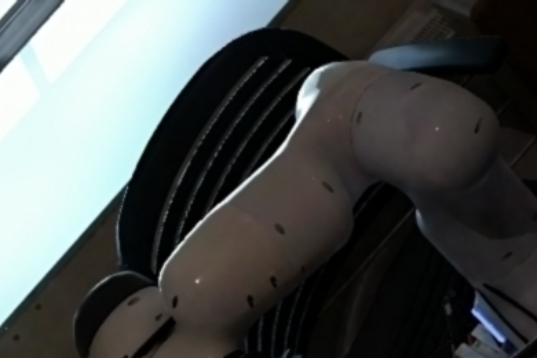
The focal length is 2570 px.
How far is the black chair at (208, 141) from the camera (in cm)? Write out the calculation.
Physical size ≈ 12.8 cm
Endpoints: (169, 107), (243, 172)
Size in the image = √((243 − 169)² + (172 − 107)²) = 98 px
Distance from the camera = focal length × physical size ÷ size in the image = 2570 × 12.8 ÷ 98 = 335.7 cm
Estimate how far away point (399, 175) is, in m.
2.479
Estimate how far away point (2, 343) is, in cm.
350.4
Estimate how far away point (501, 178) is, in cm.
256.2
